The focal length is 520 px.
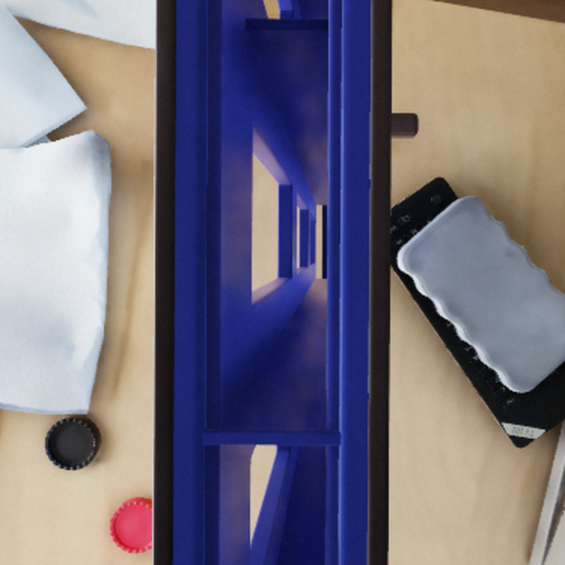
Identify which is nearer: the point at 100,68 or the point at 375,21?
the point at 375,21

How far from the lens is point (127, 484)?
0.342m

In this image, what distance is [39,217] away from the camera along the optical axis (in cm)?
32.1

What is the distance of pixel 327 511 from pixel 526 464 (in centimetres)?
33.6

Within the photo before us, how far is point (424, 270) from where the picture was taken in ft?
0.894

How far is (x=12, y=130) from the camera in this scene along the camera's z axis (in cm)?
32.3

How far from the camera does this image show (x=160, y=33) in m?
0.037

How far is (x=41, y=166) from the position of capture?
316 mm

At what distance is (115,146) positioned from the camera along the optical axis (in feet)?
1.072

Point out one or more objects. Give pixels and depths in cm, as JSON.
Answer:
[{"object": "grey scalloped block", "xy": [525, 326], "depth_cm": 27.0}, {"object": "black disc", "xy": [64, 437], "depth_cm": 33.8}]

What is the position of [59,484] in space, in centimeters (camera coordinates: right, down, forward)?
(-13.5, 12.3, 34.6)

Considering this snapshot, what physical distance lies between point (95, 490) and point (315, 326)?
306mm

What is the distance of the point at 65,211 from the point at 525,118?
0.941 feet

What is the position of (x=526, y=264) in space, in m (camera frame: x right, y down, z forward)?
(0.133, -0.011, 0.268)

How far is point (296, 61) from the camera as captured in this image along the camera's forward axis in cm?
5.5

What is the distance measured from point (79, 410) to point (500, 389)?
0.823 ft
